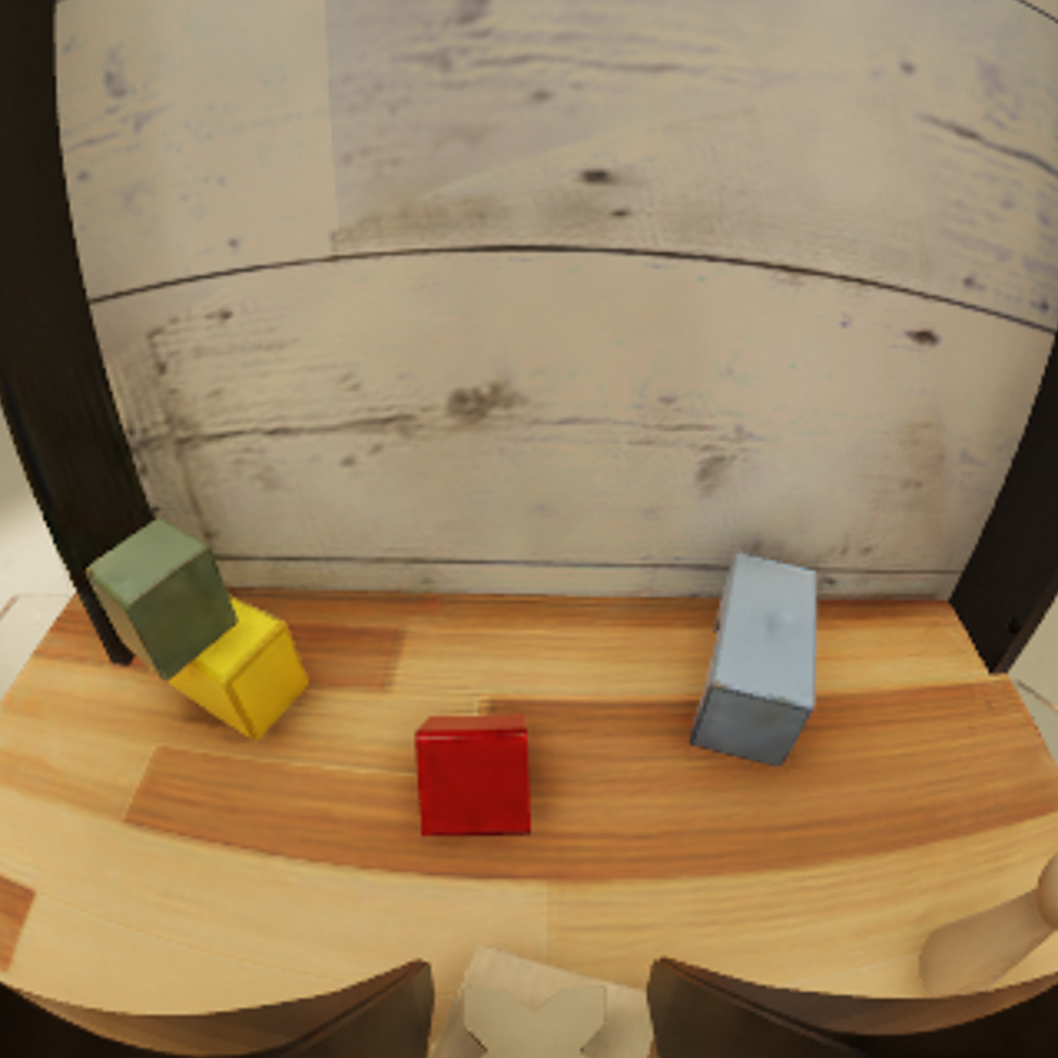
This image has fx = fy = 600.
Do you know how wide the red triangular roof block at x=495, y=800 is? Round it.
3 cm
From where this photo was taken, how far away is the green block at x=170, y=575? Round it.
14 cm
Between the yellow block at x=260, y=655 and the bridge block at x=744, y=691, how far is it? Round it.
13 cm
